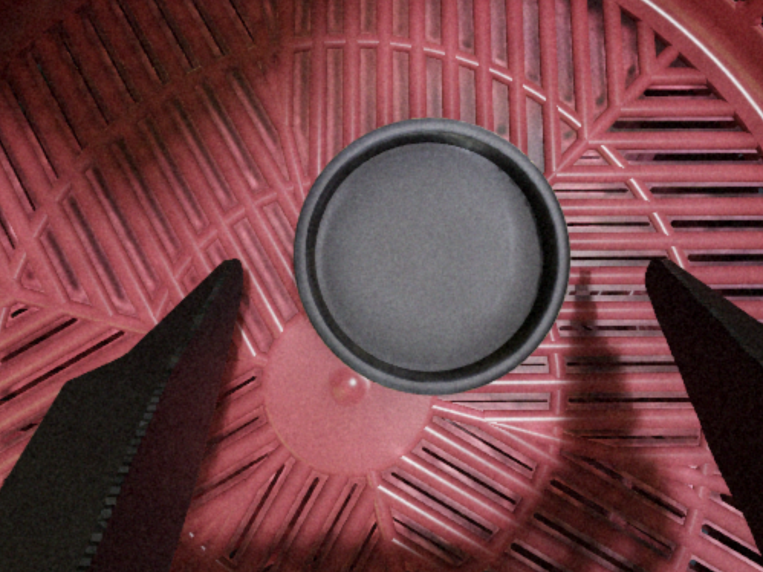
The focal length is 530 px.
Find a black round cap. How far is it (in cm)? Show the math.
Pixel: (487, 263)
Edges: (431, 118), (431, 396)
Size in the image = 396 - 118 = 278 px
True size ≈ 5.5 cm
Depth = focal length * true size / size in the image = 530 * 5.5 / 278 = 10.5 cm
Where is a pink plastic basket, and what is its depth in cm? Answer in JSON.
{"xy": [511, 5], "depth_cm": 13.4}
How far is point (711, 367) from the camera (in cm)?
8.0
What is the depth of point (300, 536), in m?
0.118
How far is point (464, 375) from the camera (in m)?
0.103
